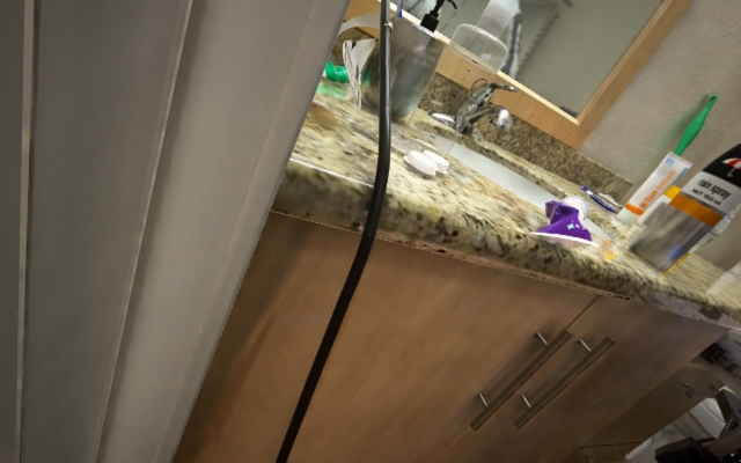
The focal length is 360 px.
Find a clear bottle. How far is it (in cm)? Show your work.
Position in the image: (476, 72)
Opposite edges: (431, 77), (477, 105)
Size in pixels = sqrt((477 - 431)^2 + (105 - 77)^2) = 54 px
True size: about 5.6 cm
Depth = focal length * true size / size in pixels = 360 * 5.6 / 54 = 37.3 cm
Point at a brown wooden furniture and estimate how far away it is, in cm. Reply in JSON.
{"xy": [688, 384], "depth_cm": 73.1}
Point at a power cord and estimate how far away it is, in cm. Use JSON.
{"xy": [386, 71], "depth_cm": 25.9}
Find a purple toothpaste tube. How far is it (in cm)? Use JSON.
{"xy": [571, 225], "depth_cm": 29.5}
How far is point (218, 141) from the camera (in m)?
0.141
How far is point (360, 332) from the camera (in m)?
0.356
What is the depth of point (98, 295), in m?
0.156
